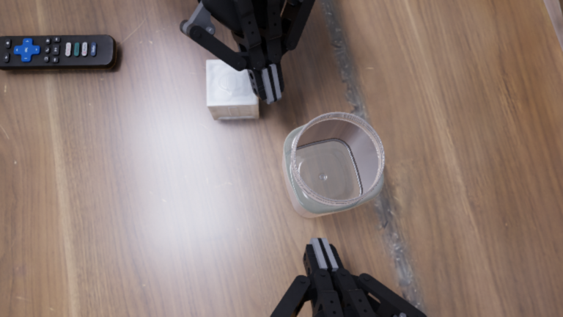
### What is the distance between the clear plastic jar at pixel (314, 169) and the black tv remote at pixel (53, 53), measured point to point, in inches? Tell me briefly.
The distance is about 13.0 inches.

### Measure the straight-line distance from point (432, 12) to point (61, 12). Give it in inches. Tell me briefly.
Roughly 18.3 inches in a straight line.

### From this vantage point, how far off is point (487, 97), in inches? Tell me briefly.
19.4 inches.

